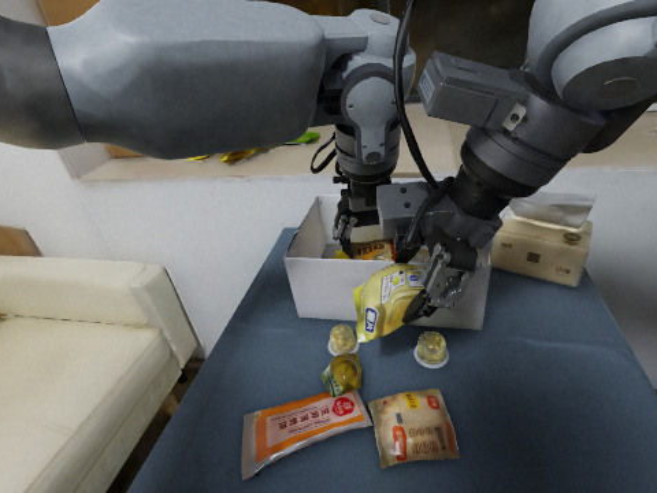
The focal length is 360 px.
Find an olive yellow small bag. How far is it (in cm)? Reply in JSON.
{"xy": [342, 367], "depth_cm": 46.2}
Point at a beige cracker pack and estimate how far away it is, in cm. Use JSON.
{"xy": [416, 430], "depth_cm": 40.4}
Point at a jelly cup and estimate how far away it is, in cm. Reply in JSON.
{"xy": [431, 341], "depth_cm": 48.2}
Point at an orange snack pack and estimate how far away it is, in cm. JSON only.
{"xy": [334, 415], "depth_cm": 42.7}
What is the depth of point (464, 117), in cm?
23.8
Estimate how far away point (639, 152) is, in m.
0.682
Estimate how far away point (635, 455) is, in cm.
37.4
